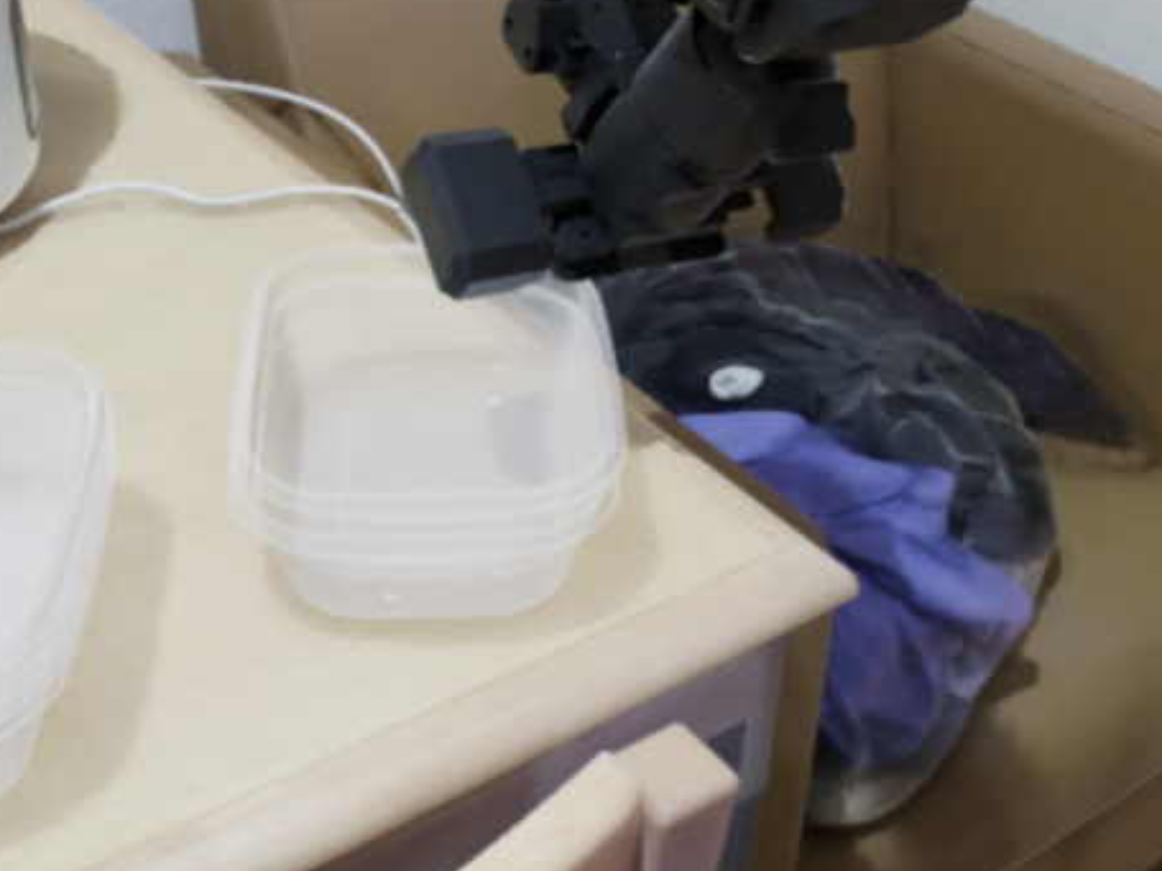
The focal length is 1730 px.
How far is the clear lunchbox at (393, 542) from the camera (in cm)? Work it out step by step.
Actual size ~ 11.9 cm
Edges: (260, 540), (577, 547)
Size in the image = sqrt((577 - 260)**2 + (547 - 540)**2) = 317 px
Depth = focal length * actual size / size in the image = 1730 * 11.9 / 317 = 64.9 cm
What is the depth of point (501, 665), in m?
0.676
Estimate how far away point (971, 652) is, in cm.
112.8
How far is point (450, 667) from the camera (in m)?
0.672
